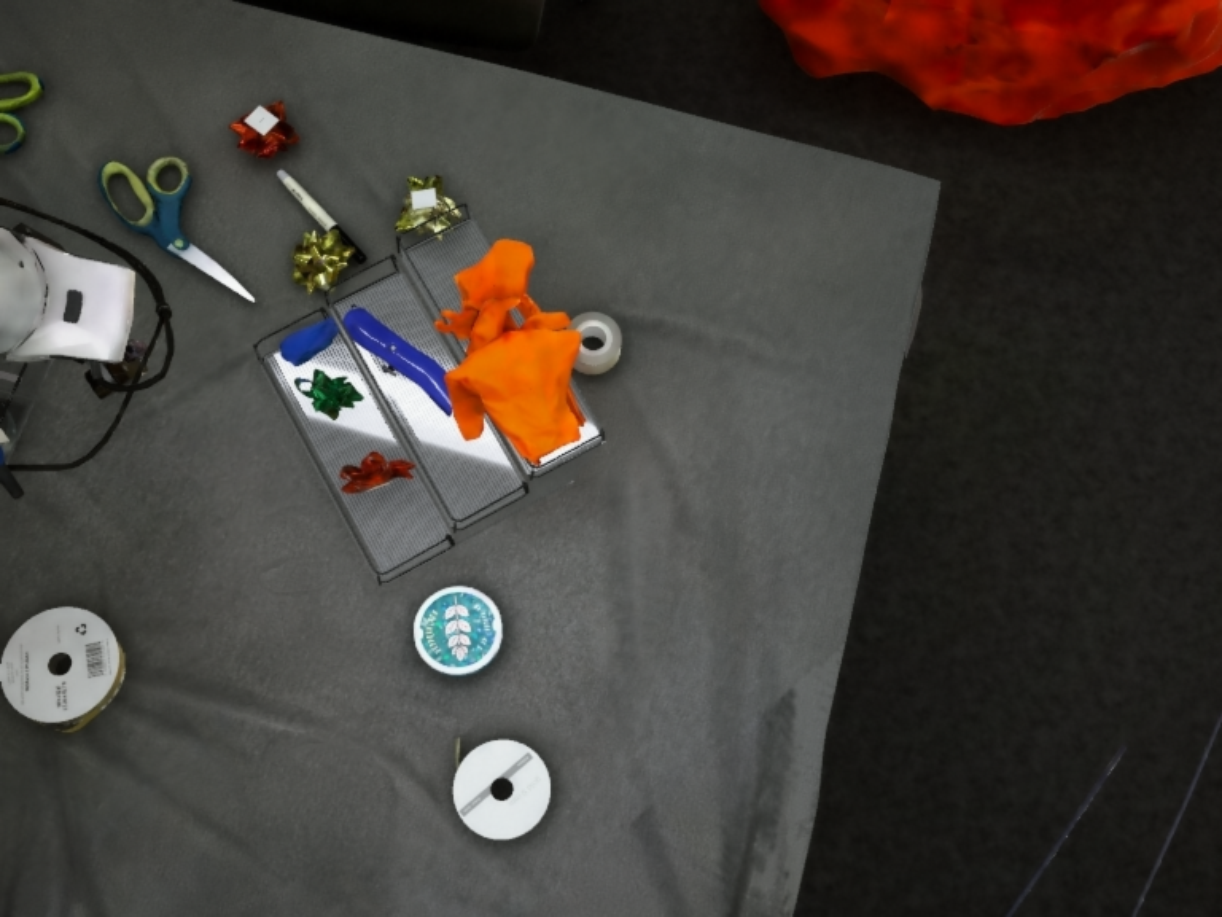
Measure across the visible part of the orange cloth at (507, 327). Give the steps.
Real size ~ 20.3 cm
Edge pixels: (493, 245), (530, 463)
Size in pixels = sqrt((530 - 493)**2 + (463 - 245)**2) = 221 px
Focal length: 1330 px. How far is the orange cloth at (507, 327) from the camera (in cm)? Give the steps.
Depth = focal length * real size / size in pixels = 1330 * 20.3 / 221 = 122.2 cm
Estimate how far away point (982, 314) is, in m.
2.10
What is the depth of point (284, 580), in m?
1.19
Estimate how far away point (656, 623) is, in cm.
119.7
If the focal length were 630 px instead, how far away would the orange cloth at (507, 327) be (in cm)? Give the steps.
Depth = focal length * real size / size in pixels = 630 * 20.3 / 221 = 57.9 cm
